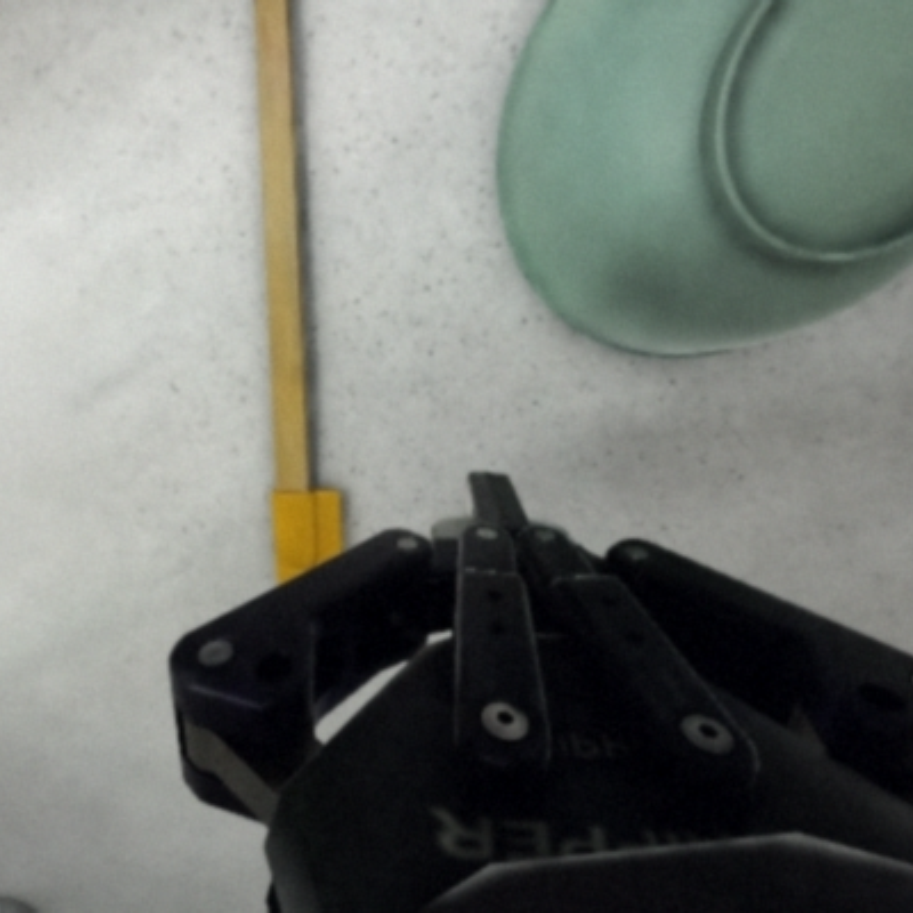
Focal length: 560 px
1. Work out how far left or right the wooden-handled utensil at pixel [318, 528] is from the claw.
left: 2.6 in
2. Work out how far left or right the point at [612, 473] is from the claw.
right: 3.1 in
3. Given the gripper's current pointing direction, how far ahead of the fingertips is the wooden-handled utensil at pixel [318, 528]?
around 3.8 in
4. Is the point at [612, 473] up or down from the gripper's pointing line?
down
